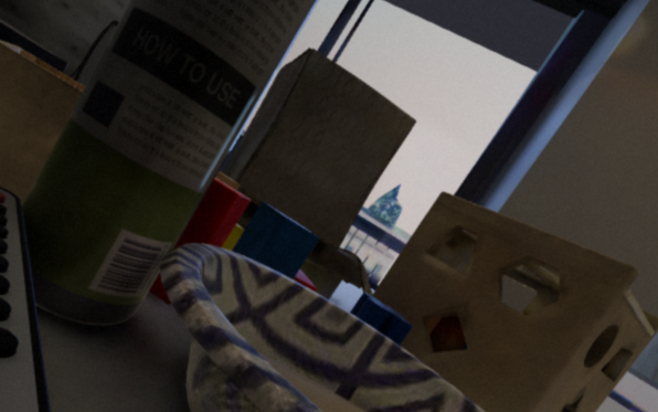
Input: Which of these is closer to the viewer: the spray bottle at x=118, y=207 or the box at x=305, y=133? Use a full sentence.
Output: When the spray bottle at x=118, y=207 and the box at x=305, y=133 are compared by distance to the camera, the closer is the spray bottle.
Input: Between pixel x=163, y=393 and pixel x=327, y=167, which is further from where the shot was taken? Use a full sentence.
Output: Between pixel x=327, y=167 and pixel x=163, y=393, the object deeper in the scene is pixel x=327, y=167.
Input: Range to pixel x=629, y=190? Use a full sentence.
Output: The camera sees pixel x=629, y=190 at a depth of 203.4 centimetres.
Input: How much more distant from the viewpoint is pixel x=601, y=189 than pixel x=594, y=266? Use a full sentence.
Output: The additional distance from the camera to pixel x=601, y=189, beyond pixel x=594, y=266, is 173.9 centimetres.
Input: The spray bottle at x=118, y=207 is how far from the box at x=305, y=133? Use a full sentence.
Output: distance from the box at x=305, y=133 to the spray bottle at x=118, y=207 is roughly 25.9 centimetres
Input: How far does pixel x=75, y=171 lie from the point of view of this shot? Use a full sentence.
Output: The z-distance from the camera to pixel x=75, y=171 is 11.8 centimetres.
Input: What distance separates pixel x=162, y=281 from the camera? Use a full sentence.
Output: The range from the camera to pixel x=162, y=281 is 10.5 centimetres.
